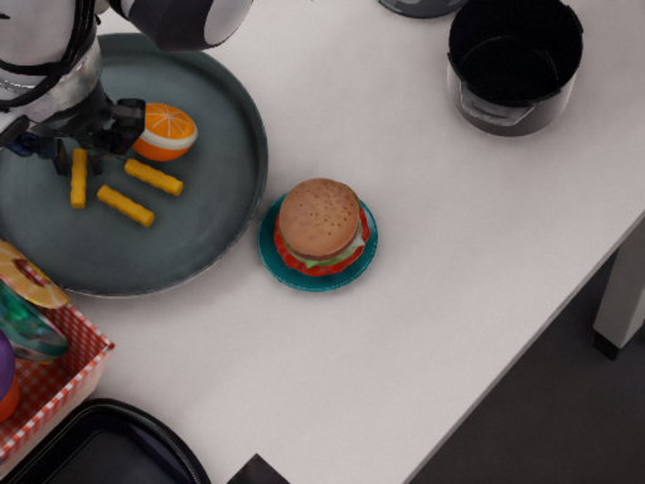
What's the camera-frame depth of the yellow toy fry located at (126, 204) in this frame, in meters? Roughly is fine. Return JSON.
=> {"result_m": 1.6}
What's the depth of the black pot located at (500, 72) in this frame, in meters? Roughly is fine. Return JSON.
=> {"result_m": 1.7}
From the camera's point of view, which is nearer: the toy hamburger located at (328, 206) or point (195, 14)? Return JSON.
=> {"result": "point (195, 14)"}
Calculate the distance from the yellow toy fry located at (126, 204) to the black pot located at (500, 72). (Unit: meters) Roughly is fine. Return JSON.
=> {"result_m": 0.4}
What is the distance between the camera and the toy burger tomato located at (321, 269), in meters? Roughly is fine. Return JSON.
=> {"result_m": 1.6}
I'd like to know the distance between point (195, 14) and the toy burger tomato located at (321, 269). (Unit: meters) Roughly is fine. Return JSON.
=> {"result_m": 0.3}
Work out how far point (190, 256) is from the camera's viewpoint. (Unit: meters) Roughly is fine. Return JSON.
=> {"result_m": 1.6}
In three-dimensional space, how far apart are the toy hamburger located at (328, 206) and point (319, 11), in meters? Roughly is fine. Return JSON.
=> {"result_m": 0.2}
